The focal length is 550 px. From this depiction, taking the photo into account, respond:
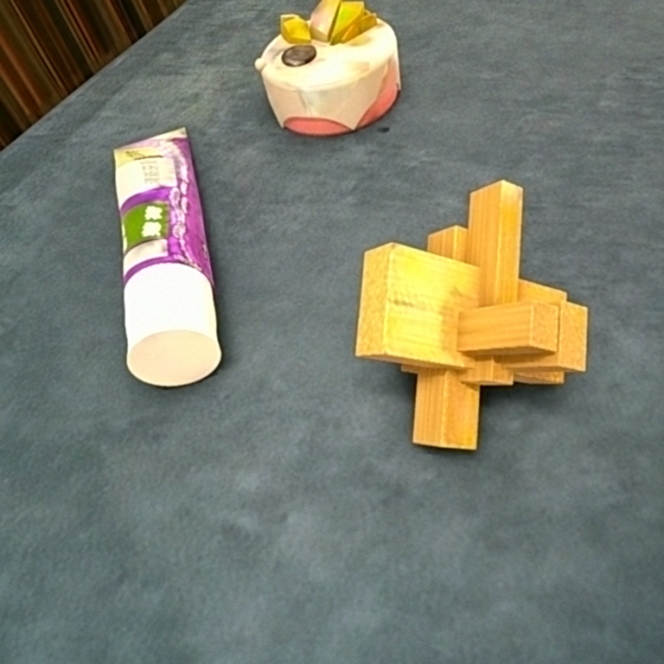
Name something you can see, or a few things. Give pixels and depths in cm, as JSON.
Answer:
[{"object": "wooden cross shaped puzzle", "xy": [500, 338], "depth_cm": 13.4}, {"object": "tube", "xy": [156, 236], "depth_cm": 20.8}]

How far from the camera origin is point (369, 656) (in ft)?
0.467

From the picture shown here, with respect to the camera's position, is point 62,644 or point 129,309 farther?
point 129,309

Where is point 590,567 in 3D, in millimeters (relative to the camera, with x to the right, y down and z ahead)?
(69, 63, 145)

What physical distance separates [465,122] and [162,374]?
7.40 inches

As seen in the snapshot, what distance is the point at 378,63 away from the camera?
26.1 centimetres

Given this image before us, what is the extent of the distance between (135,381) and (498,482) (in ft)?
0.447

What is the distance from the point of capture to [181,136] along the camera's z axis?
299 mm

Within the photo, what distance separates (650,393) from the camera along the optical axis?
17.0 centimetres

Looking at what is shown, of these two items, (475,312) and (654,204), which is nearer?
(475,312)

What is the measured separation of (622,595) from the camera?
14.0 cm

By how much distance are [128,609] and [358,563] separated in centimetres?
6.9

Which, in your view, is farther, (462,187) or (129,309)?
(462,187)

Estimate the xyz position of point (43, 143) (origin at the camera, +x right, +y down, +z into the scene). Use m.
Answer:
(-0.175, -0.115, 0.332)

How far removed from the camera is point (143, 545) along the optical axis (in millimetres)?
171

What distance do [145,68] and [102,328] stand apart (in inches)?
8.79

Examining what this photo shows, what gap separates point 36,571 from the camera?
0.172m

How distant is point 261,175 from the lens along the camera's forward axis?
273 millimetres
